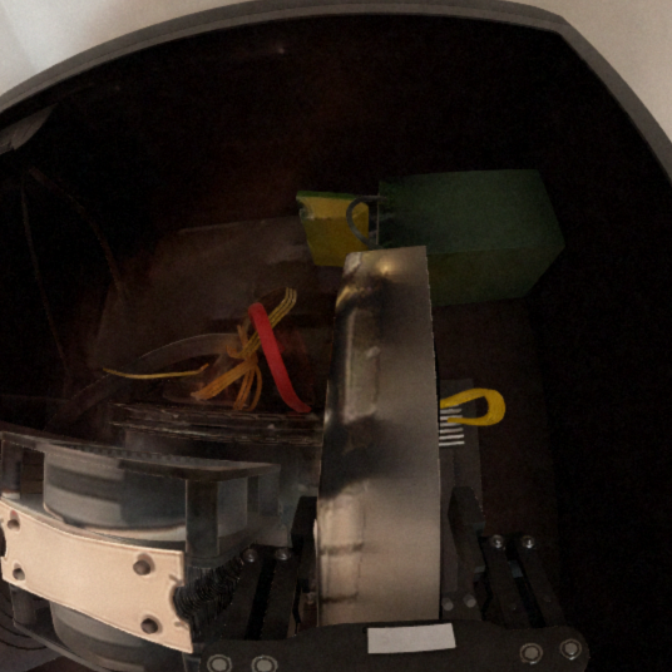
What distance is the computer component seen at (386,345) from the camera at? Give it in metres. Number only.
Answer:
0.123
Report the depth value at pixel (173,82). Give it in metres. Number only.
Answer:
0.160
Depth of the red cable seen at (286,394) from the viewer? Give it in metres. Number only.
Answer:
0.183
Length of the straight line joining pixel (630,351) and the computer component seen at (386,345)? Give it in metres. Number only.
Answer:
0.119
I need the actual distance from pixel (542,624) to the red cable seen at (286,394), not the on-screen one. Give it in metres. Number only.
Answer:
0.149
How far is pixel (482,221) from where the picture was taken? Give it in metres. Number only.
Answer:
0.190
